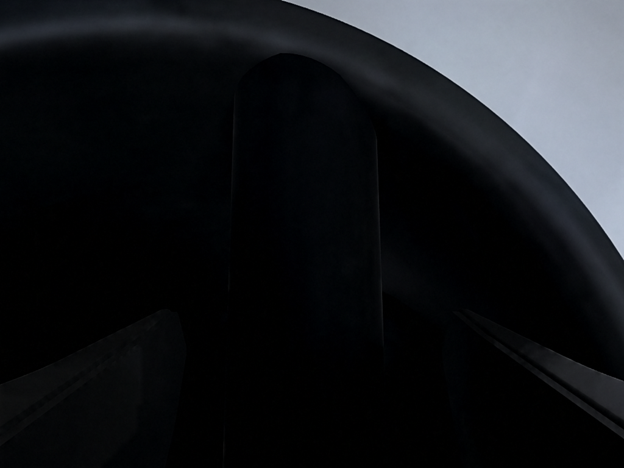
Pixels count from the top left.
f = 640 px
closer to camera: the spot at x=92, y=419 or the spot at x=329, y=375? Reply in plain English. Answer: The spot at x=92, y=419 is nearer.
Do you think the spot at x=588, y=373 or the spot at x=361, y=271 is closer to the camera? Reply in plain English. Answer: The spot at x=588, y=373 is closer.
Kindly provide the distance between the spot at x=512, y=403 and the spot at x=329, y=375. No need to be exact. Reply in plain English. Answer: Close to 3 cm.
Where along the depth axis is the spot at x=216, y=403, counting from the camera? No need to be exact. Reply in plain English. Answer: Around 23 cm.
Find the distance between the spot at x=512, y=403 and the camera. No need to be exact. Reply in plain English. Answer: Roughly 7 cm from the viewpoint.
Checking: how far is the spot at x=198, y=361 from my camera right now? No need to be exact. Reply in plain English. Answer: Looks like 24 cm.
